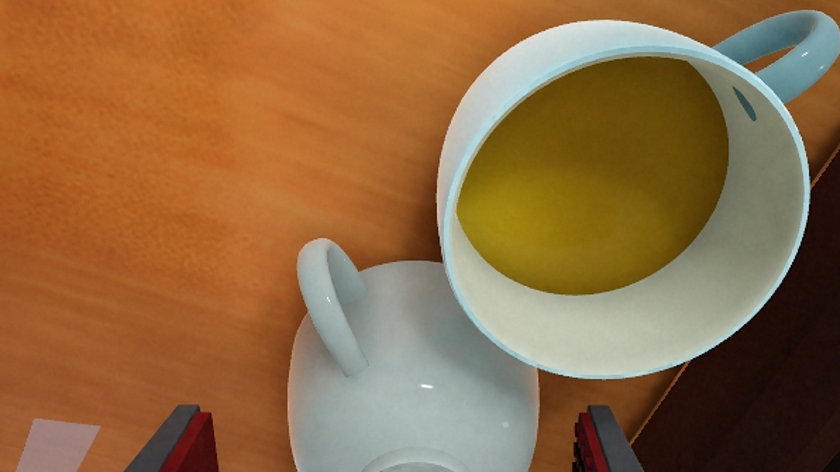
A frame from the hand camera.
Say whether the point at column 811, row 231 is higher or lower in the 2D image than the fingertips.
higher
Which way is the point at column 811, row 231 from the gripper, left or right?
right
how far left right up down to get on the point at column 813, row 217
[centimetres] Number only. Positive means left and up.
(-9.6, 4.9)
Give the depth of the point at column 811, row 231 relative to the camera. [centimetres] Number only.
15.4
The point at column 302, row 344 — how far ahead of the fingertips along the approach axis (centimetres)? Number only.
0.7
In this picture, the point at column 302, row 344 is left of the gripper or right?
left
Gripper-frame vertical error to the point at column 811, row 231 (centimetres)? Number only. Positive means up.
4.6
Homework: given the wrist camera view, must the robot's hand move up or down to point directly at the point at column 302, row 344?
up
